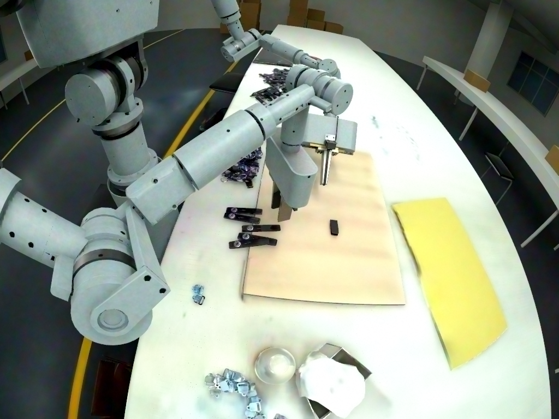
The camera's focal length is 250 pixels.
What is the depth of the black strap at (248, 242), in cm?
57.3
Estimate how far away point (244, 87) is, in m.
1.138
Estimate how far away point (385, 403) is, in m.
0.354
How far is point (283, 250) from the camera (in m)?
0.561
